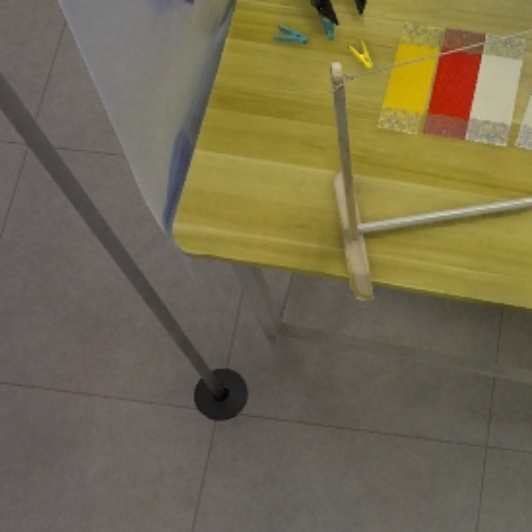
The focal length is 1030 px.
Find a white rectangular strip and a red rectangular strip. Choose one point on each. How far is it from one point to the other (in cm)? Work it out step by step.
White rectangular strip: pixel (496, 103), depth ~ 169.5 cm
Red rectangular strip: pixel (455, 99), depth ~ 169.9 cm
Offset across the image ~ 6.7 cm
Depth offset = 169.9 - 169.5 = 0.4 cm
Straight-line distance = sqrt(offset across the image**2 + depth offset**2) = sqrt(6.7**2 + 0.4**2) = 6.7 cm
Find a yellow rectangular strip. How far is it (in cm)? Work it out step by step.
Pixel: (416, 78)
Edge pixels: (390, 72), (430, 83)
Apparent size = sqrt((430 - 390)**2 + (83 - 72)**2) = 41 px
True size ~ 6.9 cm
Depth = focal length * true size / apparent size = 1030 * 6.9 / 41 = 173.3 cm
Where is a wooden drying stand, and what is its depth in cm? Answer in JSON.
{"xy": [360, 266], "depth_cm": 159.0}
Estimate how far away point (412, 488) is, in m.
2.223
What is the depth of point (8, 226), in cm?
245.7
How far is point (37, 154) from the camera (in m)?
1.245
